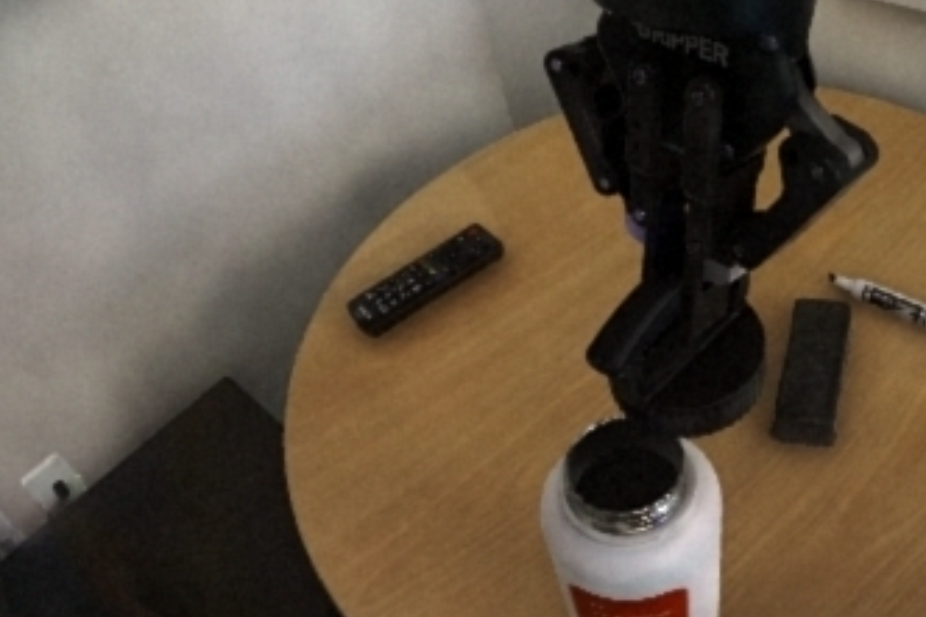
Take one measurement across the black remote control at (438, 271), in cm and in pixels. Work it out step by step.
Real span ≈ 15.8 cm
Endpoints: (356, 323), (495, 237)
Span in the image = √((495 - 356)² + (323 - 237)²) = 163 px
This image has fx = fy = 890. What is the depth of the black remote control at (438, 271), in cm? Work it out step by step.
Distance = focal length · real span / span in the image = 890 · 15.8 / 163 = 86.3 cm
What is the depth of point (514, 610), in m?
0.570
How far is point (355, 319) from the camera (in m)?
0.811
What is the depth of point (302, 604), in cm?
90.6
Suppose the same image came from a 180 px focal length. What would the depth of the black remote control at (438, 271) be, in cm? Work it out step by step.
Distance = focal length · real span / span in the image = 180 · 15.8 / 163 = 17.4 cm
